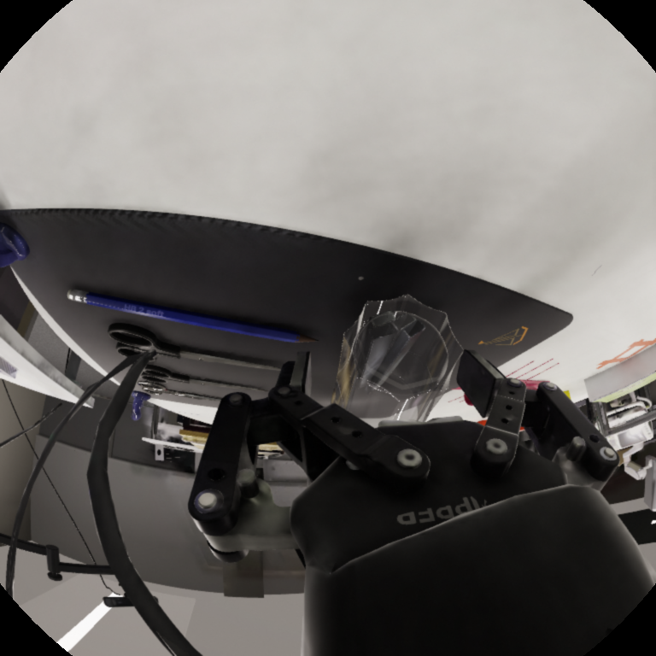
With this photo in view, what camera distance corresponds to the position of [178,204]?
9.7cm

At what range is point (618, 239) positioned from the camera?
10.0cm

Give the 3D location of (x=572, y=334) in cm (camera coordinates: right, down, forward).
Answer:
(24.0, 0.6, 20.9)

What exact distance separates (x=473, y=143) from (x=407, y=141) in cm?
2.4

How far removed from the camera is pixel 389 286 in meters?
0.147

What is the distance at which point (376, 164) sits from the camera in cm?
8.7

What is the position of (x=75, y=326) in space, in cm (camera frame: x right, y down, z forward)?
(-21.5, -0.1, 17.8)

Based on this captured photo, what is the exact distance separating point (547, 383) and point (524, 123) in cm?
10.7

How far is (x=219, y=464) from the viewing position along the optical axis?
71 mm

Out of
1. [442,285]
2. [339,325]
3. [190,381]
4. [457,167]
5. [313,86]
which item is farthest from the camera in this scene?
[190,381]

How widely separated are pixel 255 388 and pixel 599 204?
1.090 feet

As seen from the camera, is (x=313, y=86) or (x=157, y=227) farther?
(x=157, y=227)

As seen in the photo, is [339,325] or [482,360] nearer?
[482,360]

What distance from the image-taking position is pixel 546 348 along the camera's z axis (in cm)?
23.7

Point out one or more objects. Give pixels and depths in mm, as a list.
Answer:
- small black scissors (155, 372): 259 mm
- dark blue pencil (148, 307): 150 mm

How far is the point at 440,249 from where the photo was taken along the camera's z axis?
4.88 inches

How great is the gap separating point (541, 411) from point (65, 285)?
0.907ft

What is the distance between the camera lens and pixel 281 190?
9.6 cm
